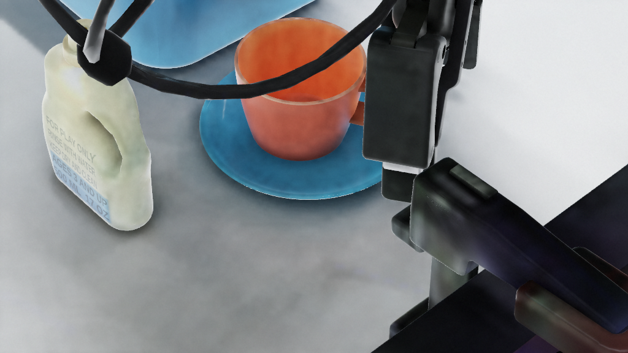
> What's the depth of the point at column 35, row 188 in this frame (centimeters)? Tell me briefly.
Looks like 97.2 cm.
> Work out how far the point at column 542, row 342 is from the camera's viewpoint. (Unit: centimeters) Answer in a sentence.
It's about 73.7 cm away.
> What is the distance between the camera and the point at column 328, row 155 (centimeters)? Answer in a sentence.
It's about 97.9 cm away.
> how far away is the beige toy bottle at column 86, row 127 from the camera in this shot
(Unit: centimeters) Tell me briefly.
Close to 92.3 cm.
